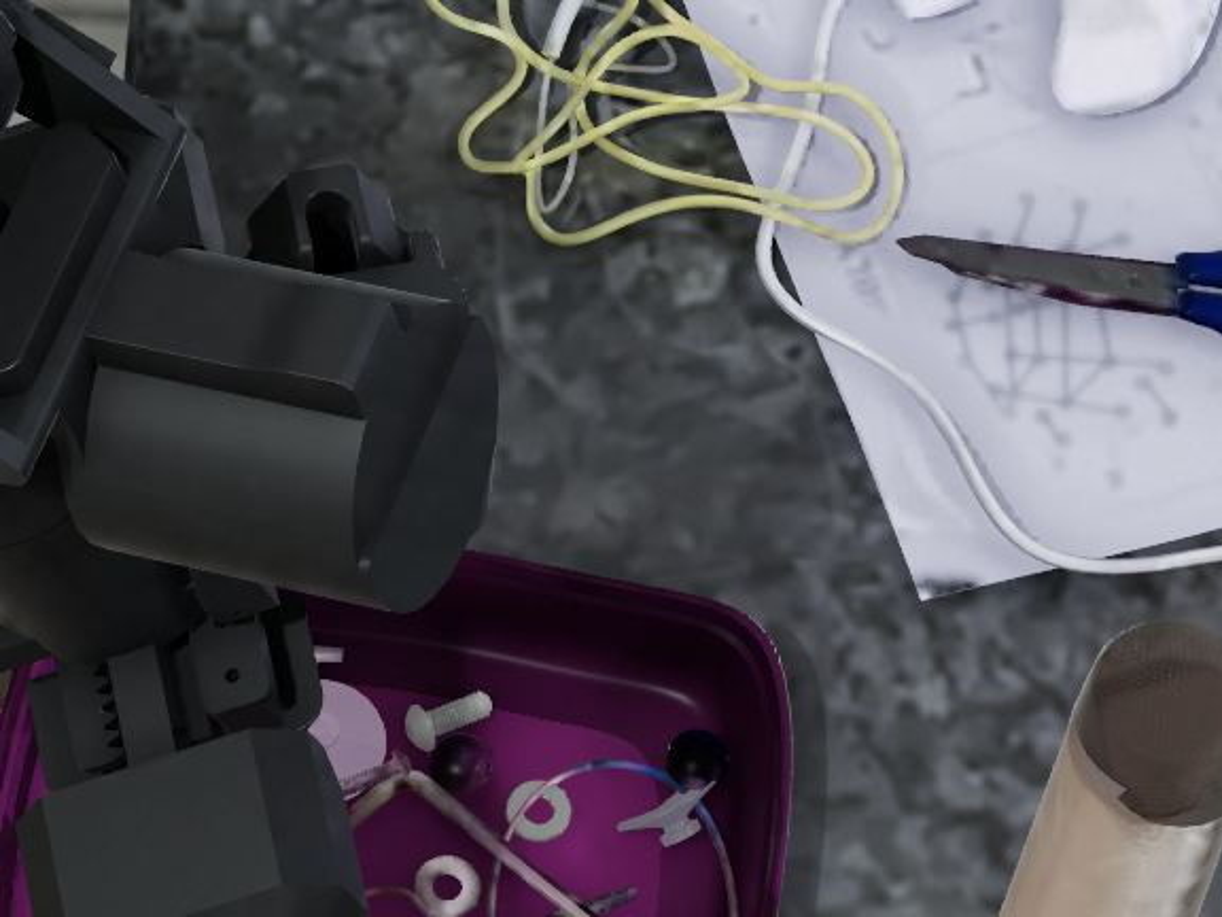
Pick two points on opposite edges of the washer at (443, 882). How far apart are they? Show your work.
Real size ≈ 1.4 cm
Opposite edges: (425, 864), (470, 909)
Size in the image = sqrt((470 - 425)^2 + (909 - 864)^2) = 64 px
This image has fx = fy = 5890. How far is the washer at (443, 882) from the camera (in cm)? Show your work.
Depth = focal length * real size / size in the image = 5890 * 1.4 / 64 = 128.8 cm
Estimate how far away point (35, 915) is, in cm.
114.8
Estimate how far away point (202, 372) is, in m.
1.04
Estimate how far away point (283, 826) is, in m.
1.14
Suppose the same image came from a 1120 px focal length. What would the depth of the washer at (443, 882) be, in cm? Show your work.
Depth = focal length * real size / size in the image = 1120 * 1.4 / 64 = 24.5 cm
